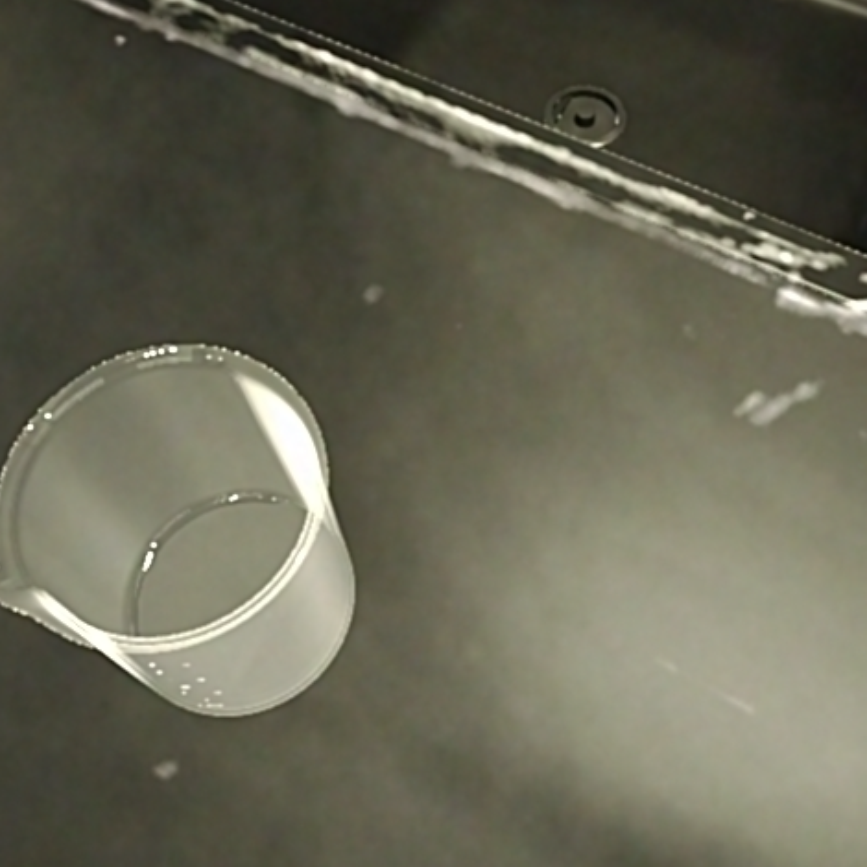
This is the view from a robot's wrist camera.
From the image, the width of the tall beaker located at (146, 534) is estimated at 10 centimetres.
The photo places the tall beaker located at (146, 534) at a depth of 32 centimetres.
